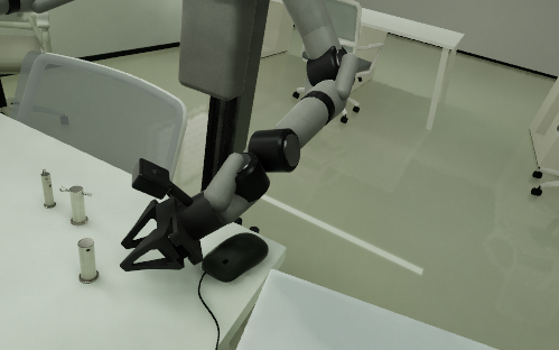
Along the viewing direction, how far away is the black computer mouse near 249,252? Answer: 58.5 cm
How far do you reckon the thin silver metal pin near 49,204 is from the wide silver metal pin near 89,261? Answer: 19.1 cm
How far from the camera would you say the spot at pixel 343,300 is? Answer: 37.4 cm
how far is it the black computer mouse near 249,252 to the spot at pixel 343,300 Answer: 23.8 cm
